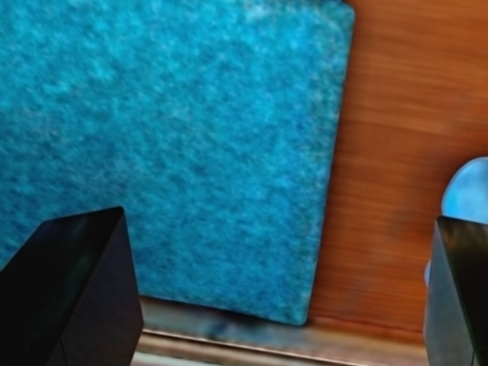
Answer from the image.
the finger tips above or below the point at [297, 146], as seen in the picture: below
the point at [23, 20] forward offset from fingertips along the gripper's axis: 6 cm
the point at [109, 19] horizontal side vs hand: left
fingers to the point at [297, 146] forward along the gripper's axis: 6 cm
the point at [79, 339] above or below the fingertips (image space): below
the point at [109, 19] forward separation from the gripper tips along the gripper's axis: 6 cm
